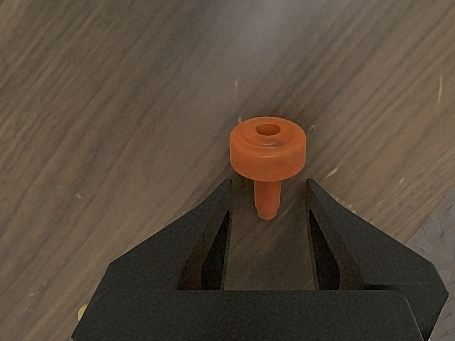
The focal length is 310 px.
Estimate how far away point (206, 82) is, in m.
0.149
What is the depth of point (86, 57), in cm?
14.7
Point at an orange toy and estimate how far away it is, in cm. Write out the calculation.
Position in the image: (250, 148)
Opposite edges: (234, 168), (302, 168)
Size in pixels = 302 - 234 = 68 px
Real size ≈ 2.9 cm
Depth = focal length * real size / size in pixels = 310 * 2.9 / 68 = 13.2 cm
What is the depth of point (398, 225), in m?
0.166
